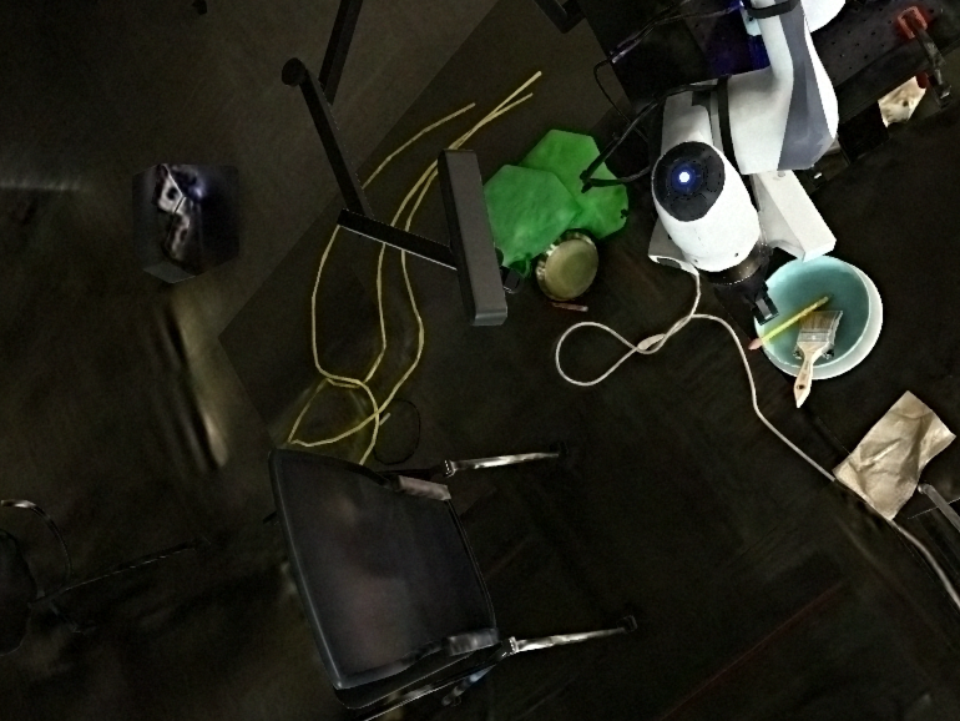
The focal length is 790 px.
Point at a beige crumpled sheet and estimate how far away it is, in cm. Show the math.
Pixel: (890, 449)
Edge pixels: (861, 496), (932, 410)
Size in pixels = sqrt((932 - 861)^2 + (496 - 410)^2) = 112 px
True size: about 15.8 cm
Depth = focal length * true size / size in pixels = 790 * 15.8 / 112 = 111.4 cm
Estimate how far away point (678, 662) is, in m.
1.99
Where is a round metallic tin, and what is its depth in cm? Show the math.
Pixel: (559, 266)
Edge pixels: (542, 291), (595, 244)
Size in pixels = sqrt((595 - 542)^2 + (291 - 244)^2) = 71 px
True size: about 20.3 cm
Depth = focal length * true size / size in pixels = 790 * 20.3 / 71 = 225.9 cm
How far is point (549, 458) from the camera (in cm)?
222.8
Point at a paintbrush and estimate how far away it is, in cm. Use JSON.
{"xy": [808, 341], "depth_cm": 117.7}
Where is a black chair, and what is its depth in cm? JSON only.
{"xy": [388, 613], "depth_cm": 146.8}
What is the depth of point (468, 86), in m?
2.52
